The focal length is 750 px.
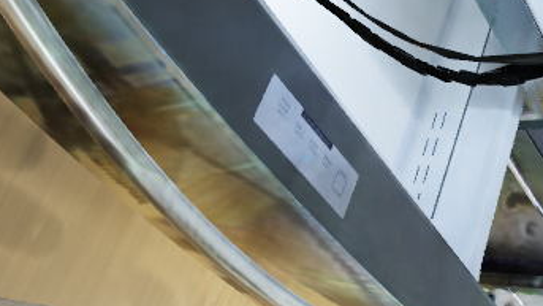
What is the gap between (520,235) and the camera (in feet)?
5.618

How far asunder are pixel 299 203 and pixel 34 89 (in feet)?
0.826

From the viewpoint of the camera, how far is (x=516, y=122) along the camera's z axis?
42.25 inches

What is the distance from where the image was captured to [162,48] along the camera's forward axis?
51.6 centimetres

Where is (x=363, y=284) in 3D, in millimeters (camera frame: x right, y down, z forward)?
(87, 126, 737)

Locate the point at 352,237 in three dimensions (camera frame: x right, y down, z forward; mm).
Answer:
(72, 75, 689)

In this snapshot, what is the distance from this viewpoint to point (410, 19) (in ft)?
3.601

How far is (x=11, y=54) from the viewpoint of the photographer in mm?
608

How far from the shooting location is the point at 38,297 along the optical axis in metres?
1.381

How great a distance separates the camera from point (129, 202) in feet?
2.563

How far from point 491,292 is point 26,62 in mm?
1495

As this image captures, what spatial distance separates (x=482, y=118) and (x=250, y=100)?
559 mm

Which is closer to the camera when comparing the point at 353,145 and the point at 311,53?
the point at 353,145

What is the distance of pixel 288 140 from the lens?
0.622m

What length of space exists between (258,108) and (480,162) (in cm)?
51.9

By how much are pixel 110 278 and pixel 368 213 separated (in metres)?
0.925

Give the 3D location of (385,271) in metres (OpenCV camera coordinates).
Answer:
(0.107, 0.112, 0.731)

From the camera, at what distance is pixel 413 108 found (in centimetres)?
109.9

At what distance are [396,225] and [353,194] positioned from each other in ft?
0.262
